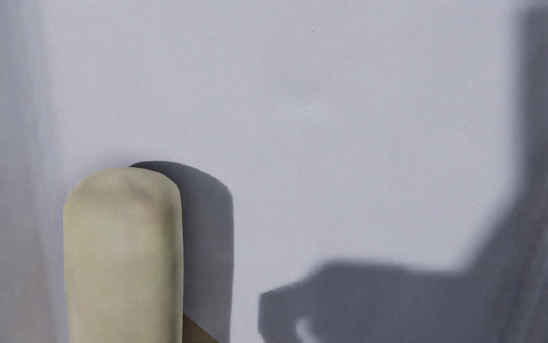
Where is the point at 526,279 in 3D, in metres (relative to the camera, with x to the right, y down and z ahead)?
(0.065, 0.028, 0.120)

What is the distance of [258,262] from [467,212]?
0.054m

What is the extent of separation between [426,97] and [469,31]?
0.052 feet

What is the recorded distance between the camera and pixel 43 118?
0.360 ft

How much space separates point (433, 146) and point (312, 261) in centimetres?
4.2

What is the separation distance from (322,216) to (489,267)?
4.6 cm

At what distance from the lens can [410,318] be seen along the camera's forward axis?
12.8 cm

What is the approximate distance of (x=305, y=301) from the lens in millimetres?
128

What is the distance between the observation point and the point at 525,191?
11.1 cm

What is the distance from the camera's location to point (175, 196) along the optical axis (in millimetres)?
100

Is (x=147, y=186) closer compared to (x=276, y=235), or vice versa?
(x=147, y=186)

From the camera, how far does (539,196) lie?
0.364ft

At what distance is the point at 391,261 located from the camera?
12.1 cm

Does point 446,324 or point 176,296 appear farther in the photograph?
point 446,324

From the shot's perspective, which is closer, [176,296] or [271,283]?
[176,296]

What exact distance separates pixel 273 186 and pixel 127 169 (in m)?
0.035

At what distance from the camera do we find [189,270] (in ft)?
0.413

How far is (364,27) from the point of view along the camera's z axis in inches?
3.86

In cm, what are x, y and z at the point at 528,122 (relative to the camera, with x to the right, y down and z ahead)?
(5.7, -1.1, 10.4)

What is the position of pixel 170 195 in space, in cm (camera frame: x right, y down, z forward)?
(-2.2, 0.5, 9.9)

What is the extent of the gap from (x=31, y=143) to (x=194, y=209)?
41mm
